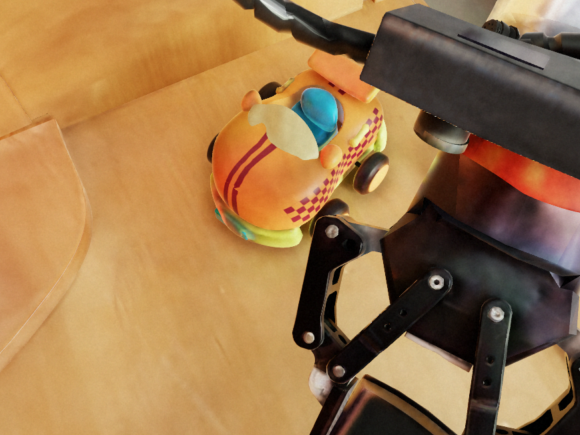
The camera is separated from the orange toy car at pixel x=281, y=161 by 14.5 inches.
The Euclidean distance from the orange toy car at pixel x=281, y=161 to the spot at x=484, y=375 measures 6.5 inches.
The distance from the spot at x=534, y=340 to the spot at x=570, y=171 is 4.1 inches.
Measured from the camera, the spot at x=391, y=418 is 11.4 inches away.
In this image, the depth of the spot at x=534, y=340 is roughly 10.2 inches.
